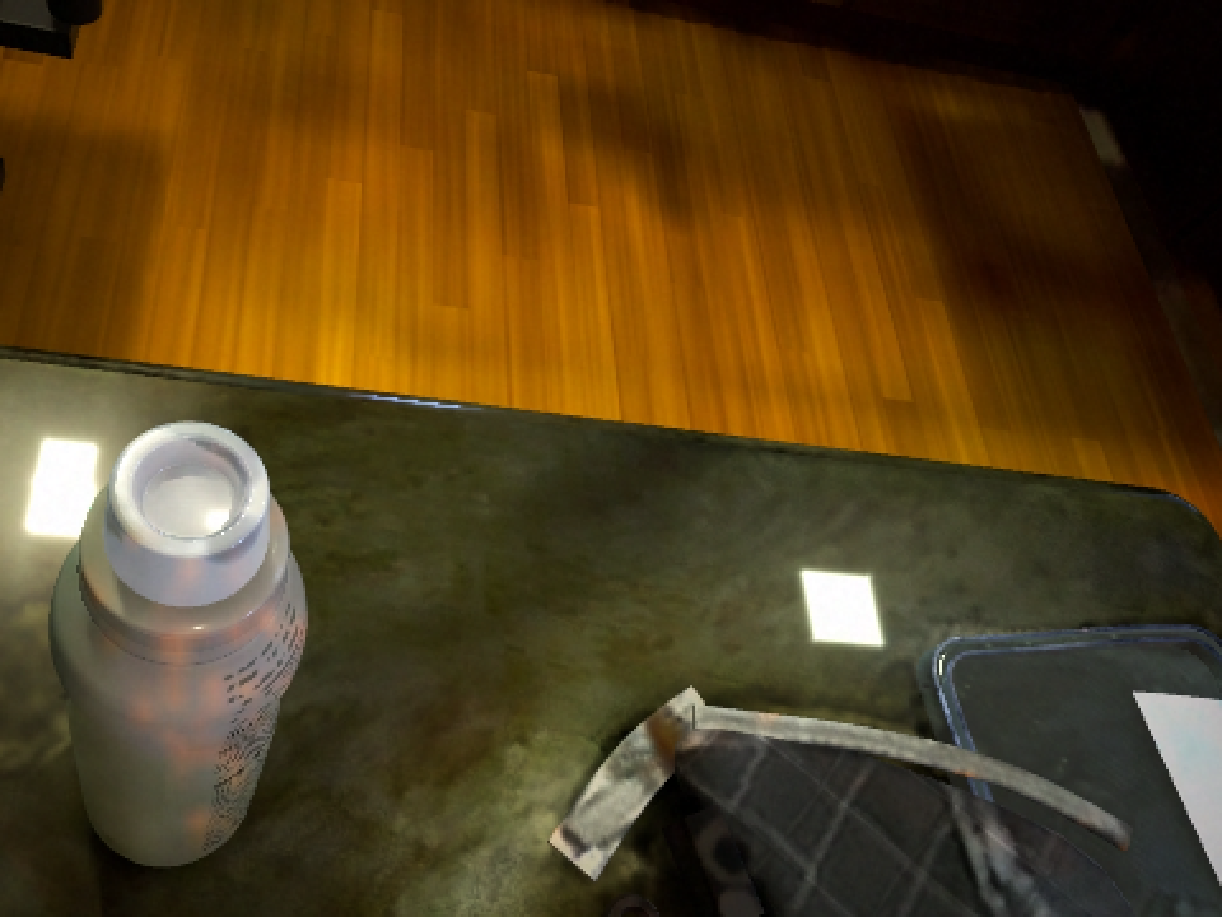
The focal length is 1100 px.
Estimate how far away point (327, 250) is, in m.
1.666
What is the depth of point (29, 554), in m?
0.383
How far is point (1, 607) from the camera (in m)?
0.371
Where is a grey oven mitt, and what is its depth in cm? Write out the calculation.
Pixel: (841, 818)
Endpoints: (595, 773), (1109, 879)
Span in the image = sqrt((1109 - 595)^2 + (879 - 773)^2) = 525 px
Physical span: about 19.1 cm
Distance = focal length * physical span / span in the image = 1100 * 19.1 / 525 = 40.0 cm
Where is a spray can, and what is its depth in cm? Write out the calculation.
Pixel: (131, 722)
Endpoints: (56, 670), (288, 685)
Span in the image = sqrt((288 - 56)^2 + (685 - 670)^2) = 232 px
Physical span: about 4.6 cm
Distance = focal length * physical span / span in the image = 1100 * 4.6 / 232 = 21.8 cm
